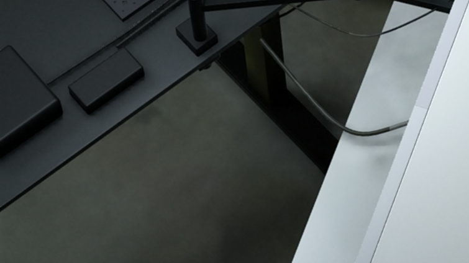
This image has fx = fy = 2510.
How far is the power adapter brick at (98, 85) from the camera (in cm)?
457.3
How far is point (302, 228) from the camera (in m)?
5.460
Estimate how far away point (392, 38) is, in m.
4.624
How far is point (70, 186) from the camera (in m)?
5.536
